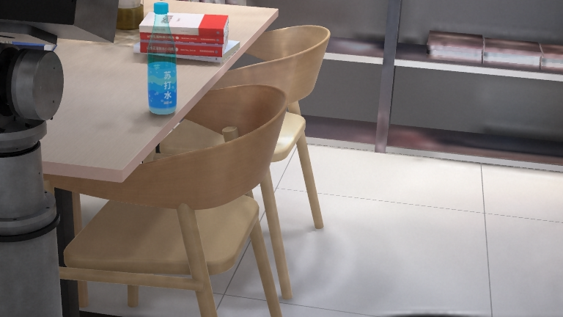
width of the water bottle @ x=164, y=87 (centimetres)	6
longest extent of the water bottle @ x=164, y=87 (centimetres)	20
the water bottle @ x=164, y=87 / the chair @ x=162, y=222 distance (centimetres)	39
